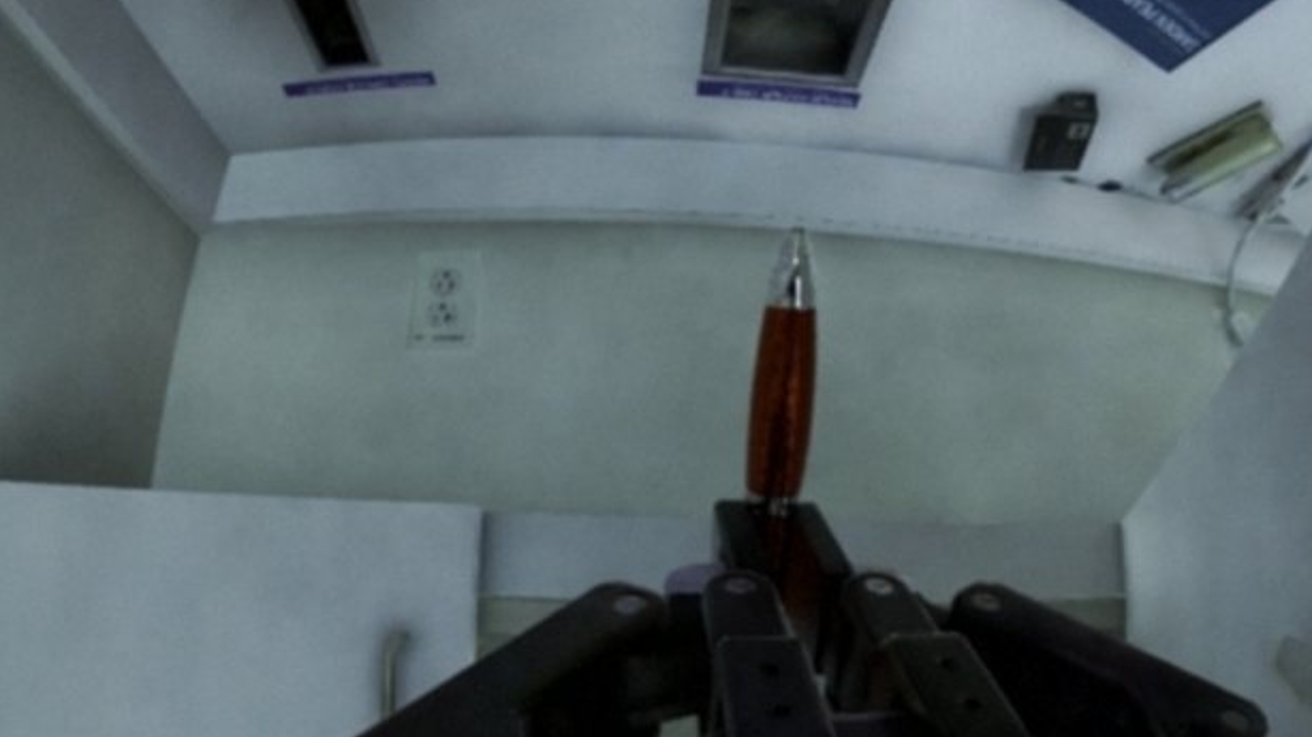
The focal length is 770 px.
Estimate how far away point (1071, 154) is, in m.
0.742
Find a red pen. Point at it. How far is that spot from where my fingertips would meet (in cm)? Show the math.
Where the fingertips would meet: pixel (761, 541), depth ≈ 17.2 cm
Red pen: pixel (772, 413), depth ≈ 15.0 cm
Ahead = object depth − fingertip depth = 15.0 − 17.2 = -2.2 cm
Right of the fingertips ≈ -0.1 cm
Down from the fingertips ≈ -2.7 cm
Total distance = √(ahead² + right² + down²) = √((-2.2)² + (-0.1)² + (-2.7)²) = 3.5 cm
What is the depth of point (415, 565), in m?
0.420
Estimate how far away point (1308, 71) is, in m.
0.538
